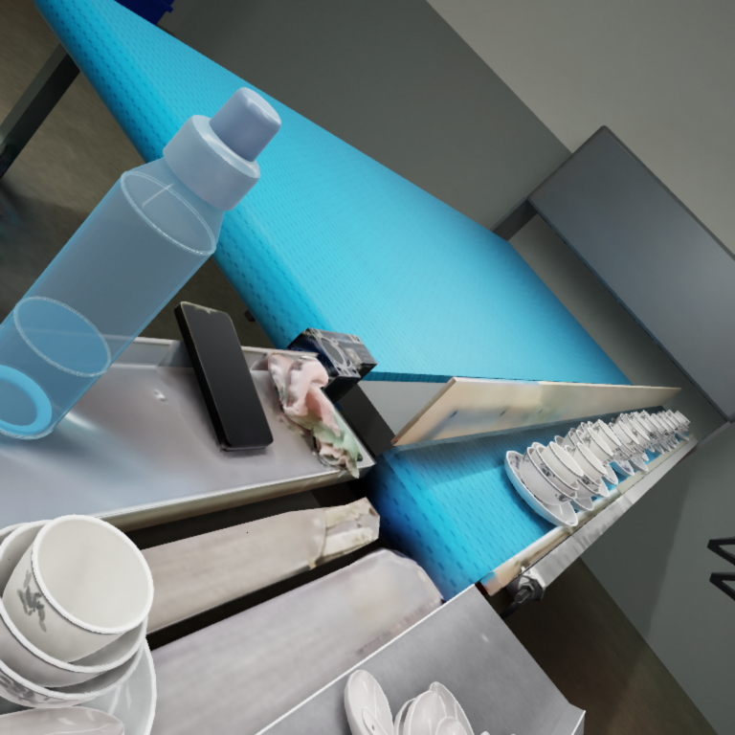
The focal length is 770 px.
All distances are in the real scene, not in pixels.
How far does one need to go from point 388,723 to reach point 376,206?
1782mm

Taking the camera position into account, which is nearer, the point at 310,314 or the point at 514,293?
the point at 310,314

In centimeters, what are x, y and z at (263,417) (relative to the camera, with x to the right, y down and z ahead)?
(-10.2, 4.9, 76.0)

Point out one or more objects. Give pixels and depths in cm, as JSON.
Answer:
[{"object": "black phone", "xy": [215, 326], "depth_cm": 76.5}, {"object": "translucent blue water bottle", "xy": [156, 240], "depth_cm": 44.9}, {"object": "pink-green crumpled cloth", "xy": [345, 447], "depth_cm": 84.6}]

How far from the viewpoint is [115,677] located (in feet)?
1.413

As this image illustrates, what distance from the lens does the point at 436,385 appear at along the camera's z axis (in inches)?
58.14

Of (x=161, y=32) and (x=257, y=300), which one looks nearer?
(x=257, y=300)

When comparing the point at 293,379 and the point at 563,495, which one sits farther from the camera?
the point at 563,495

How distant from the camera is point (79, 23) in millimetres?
1450

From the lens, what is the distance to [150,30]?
168.2 centimetres

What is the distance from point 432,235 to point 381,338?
48.49 inches

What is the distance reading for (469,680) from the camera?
0.703 m

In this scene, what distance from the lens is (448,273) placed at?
7.550 ft

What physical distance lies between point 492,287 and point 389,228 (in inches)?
29.02

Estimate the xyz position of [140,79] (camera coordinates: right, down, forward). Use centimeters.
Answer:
(-41.3, -52.2, 140.7)

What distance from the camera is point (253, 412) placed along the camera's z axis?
74.8cm

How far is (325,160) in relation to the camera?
211.2 centimetres

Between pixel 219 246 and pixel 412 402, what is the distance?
1.354 feet
